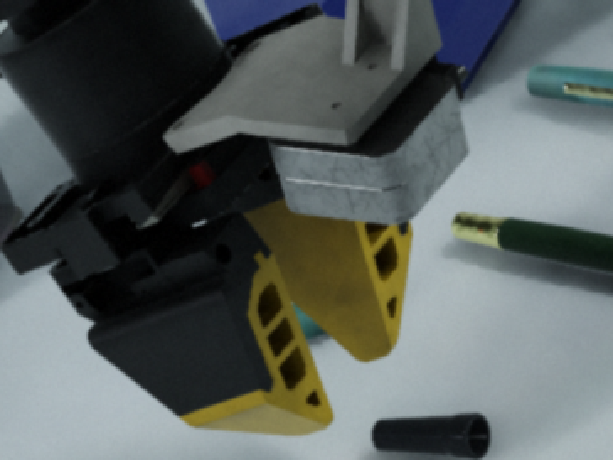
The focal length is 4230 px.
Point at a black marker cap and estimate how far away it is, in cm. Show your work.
Location: (421, 432)
Edges: (372, 436), (490, 436)
Size in pixels = 490 − 372 = 118 px
Actual size ≈ 3.6 cm
Distance from the camera = focal length × actual size / size in pixels = 4230 × 3.6 / 118 = 129.1 cm
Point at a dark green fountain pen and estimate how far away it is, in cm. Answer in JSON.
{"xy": [553, 236], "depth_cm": 131.2}
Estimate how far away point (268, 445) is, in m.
1.29
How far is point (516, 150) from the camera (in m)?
1.38
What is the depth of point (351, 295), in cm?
124.6
